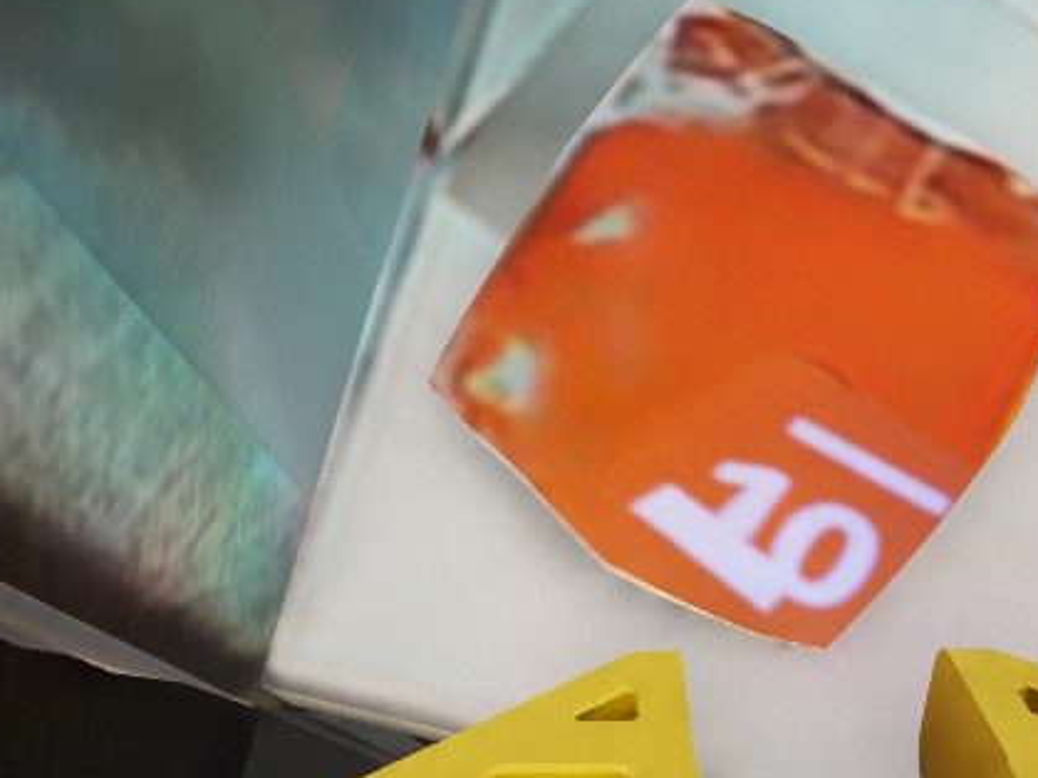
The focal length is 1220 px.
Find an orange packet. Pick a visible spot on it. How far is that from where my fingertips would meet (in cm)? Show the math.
Where the fingertips would meet: pixel (805, 682), depth ≈ 10.6 cm
Orange packet: pixel (779, 462), depth ≈ 16.0 cm
Ahead = object depth - fingertip depth = 16.0 - 10.6 = 5.4 cm
Right of the fingertips ≈ 0.4 cm
Down from the fingertips ≈ -2.4 cm
Distance = √(ahead² + right² + down²) = √(5.4² + 0.4² + (-2.4)²) = 5.9 cm
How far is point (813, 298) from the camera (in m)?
0.166
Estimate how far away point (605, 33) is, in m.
0.179
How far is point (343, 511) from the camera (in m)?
0.161
